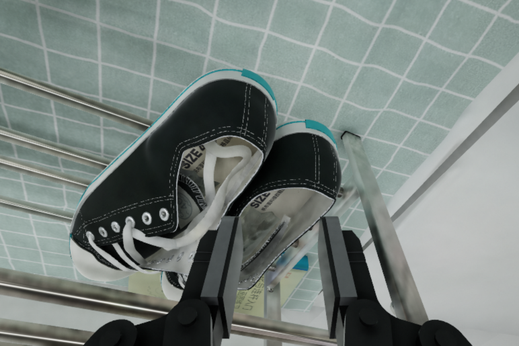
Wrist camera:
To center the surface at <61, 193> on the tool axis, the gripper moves 28.8 centimeters to the left and 16.6 centimeters down.
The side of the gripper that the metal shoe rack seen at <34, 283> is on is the left.
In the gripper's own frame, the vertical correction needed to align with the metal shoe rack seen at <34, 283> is 3.7 centimeters down.
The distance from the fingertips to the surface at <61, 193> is 41.1 centimeters.
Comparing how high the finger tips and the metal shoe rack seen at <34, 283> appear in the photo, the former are higher.
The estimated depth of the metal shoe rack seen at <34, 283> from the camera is 15.4 centimeters.
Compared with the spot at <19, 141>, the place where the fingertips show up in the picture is lower.
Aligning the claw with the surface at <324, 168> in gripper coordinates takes 2.9 centimeters to the right and 2.6 centimeters down.
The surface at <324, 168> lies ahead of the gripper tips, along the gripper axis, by 9.2 centimeters.
